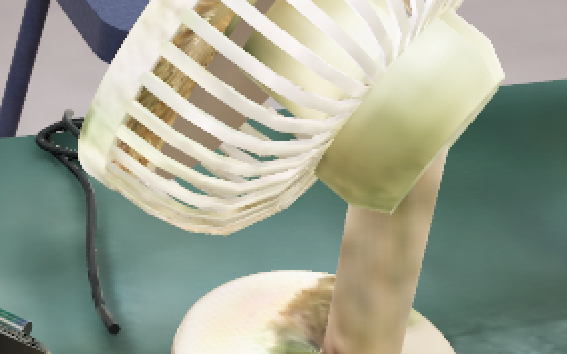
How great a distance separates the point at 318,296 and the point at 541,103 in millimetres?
291

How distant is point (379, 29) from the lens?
0.378 metres

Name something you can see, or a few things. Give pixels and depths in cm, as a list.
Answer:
- black cable [63, 155]: 65.2 cm

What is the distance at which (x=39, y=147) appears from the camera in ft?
2.174

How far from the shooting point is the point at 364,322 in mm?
466

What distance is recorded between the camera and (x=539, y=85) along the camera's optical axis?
2.621 feet

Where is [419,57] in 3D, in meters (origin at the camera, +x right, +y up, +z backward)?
(0.037, 0.033, -0.403)

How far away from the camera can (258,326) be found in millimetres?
511

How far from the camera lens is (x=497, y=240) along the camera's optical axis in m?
0.665

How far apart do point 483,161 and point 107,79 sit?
36.6 centimetres

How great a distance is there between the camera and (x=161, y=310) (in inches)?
22.88

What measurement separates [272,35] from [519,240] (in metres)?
0.326

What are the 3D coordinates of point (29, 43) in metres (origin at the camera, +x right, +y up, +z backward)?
(-0.277, 0.146, -1.611)

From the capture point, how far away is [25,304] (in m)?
0.569
